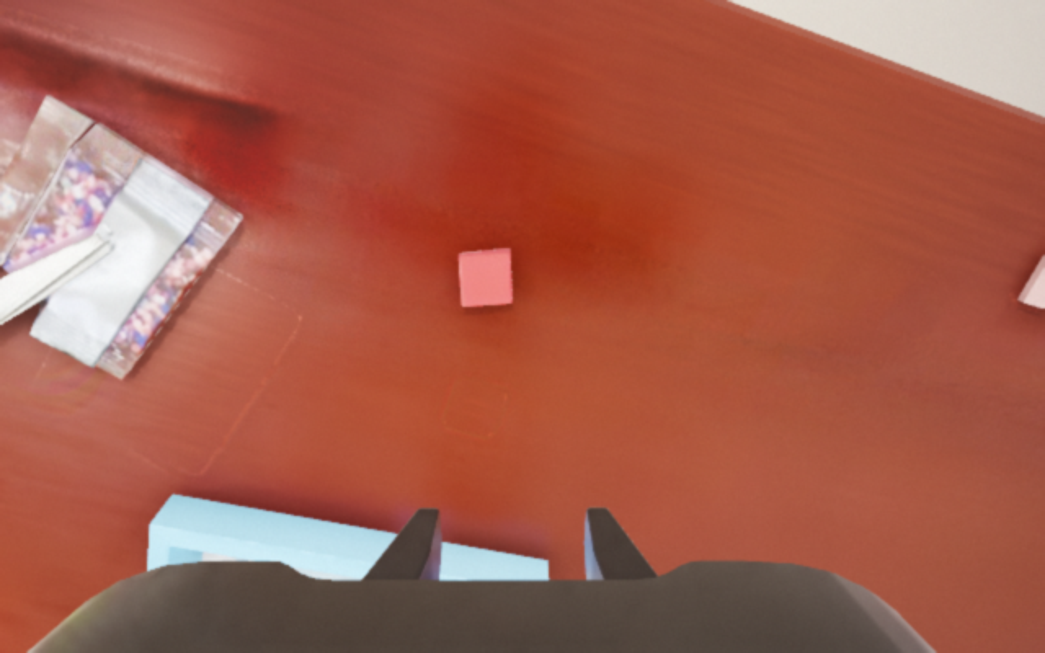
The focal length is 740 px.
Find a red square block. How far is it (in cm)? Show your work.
Pixel: (482, 271)
Edge pixels: (484, 249), (487, 304)
Apparent size = √((487 - 484)² + (304 - 249)²) = 55 px
True size ≈ 1.8 cm
Depth = focal length · true size / apparent size = 740 · 1.8 / 55 = 24.2 cm
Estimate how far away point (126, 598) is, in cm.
3.4
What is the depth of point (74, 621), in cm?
3.3
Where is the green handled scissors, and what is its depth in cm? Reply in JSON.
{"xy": [26, 279], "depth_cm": 22.4}
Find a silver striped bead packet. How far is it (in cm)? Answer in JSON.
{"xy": [82, 324], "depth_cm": 23.3}
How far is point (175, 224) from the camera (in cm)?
22.2
